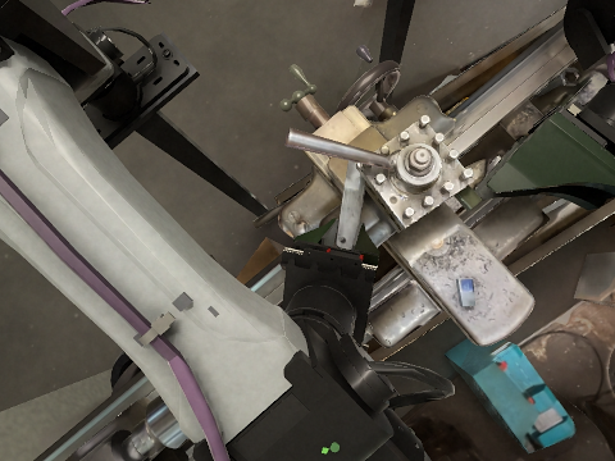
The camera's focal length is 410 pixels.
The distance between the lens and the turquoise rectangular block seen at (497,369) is 120.8 centimetres.
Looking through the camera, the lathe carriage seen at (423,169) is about 34.6 centimetres away.
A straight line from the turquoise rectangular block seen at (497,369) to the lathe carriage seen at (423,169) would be 107.2 centimetres long.
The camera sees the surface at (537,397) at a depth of 119.0 centimetres.
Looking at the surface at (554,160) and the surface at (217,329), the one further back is the surface at (554,160).
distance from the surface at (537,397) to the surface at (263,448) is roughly 127.1 centimetres
